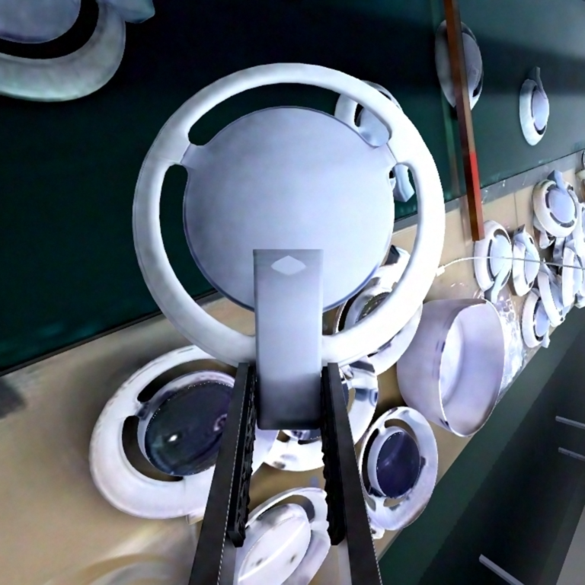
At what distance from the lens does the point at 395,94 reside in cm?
38.5

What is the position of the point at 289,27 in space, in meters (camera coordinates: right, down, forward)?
(-0.003, -0.267, 0.291)

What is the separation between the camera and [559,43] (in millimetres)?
735

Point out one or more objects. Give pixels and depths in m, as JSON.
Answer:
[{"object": "white fixture", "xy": [532, 105], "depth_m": 0.606}, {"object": "white round bowl", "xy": [449, 384], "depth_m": 0.456}, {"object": "stick", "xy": [465, 136], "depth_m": 0.436}, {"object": "grey slotted disc", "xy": [109, 50], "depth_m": 0.197}]

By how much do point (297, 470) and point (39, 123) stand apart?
339mm

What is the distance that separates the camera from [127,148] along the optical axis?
0.216 m

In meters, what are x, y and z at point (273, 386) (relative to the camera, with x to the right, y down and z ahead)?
(-0.008, 0.037, 0.114)

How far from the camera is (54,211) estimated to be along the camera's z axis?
0.194 metres

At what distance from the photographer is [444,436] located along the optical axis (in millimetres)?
462

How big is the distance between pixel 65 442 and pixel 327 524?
0.250 meters

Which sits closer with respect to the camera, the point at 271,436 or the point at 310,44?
the point at 271,436

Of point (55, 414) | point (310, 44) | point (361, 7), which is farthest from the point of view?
point (361, 7)

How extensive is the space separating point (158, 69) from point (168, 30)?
0.114ft

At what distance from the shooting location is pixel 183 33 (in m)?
0.235

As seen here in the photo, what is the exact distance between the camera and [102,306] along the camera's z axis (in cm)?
21.0

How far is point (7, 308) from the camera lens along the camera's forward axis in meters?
0.183

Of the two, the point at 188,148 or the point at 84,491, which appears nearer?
the point at 188,148

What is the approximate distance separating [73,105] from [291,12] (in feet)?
0.766
